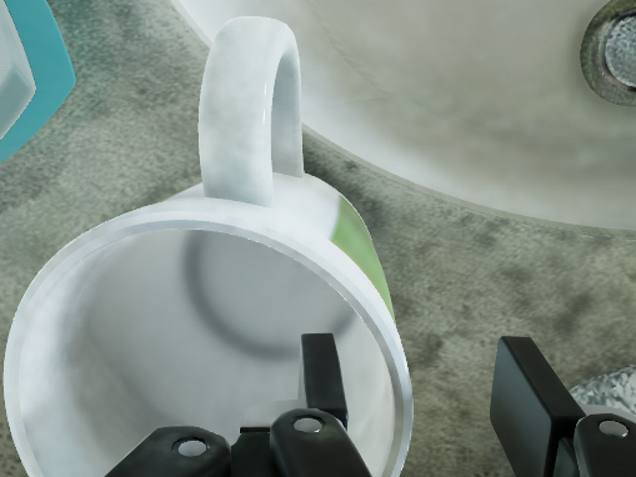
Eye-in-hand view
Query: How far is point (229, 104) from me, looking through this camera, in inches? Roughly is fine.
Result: Looks like 6 inches.
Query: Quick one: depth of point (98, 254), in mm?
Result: Maybe 174 millimeters.
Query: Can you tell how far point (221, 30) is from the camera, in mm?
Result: Roughly 168 millimeters.
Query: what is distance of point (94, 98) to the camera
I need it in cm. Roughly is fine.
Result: Roughly 26 centimeters from the viewpoint.
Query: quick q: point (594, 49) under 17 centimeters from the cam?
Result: no
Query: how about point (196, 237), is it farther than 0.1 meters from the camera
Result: yes
